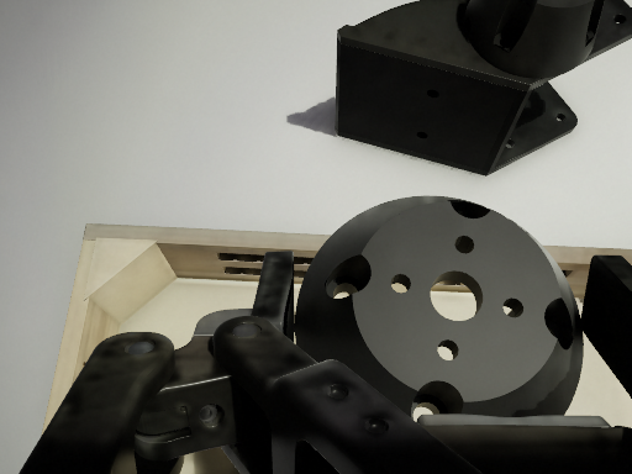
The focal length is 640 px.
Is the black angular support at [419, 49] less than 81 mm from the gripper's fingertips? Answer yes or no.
no
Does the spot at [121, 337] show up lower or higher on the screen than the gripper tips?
lower
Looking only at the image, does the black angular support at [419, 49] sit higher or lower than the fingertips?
higher
